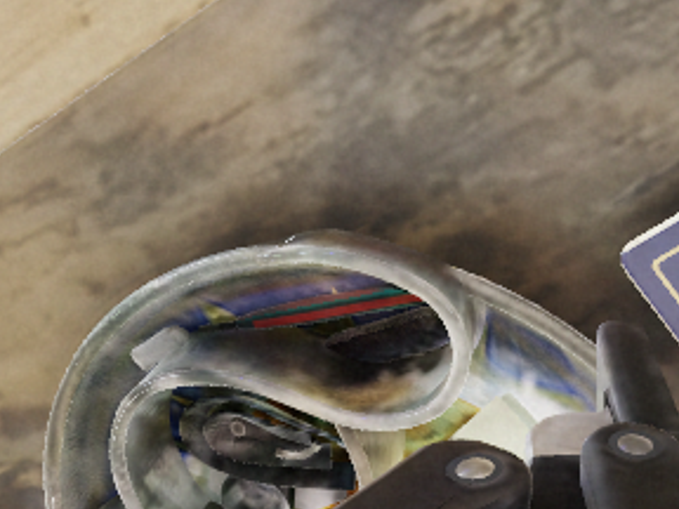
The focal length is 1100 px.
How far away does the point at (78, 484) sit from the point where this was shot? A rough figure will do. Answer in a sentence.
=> The point at (78, 484) appears at a camera distance of 46 centimeters.
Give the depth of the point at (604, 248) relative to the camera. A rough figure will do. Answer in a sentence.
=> Seen from the camera, the point at (604, 248) lies at a depth of 37 centimeters.
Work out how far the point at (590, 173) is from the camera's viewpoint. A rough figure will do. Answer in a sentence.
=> From the viewpoint of this photo, the point at (590, 173) is 36 centimeters away.
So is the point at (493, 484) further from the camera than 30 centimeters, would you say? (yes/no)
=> no
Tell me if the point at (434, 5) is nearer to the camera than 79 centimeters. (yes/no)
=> yes
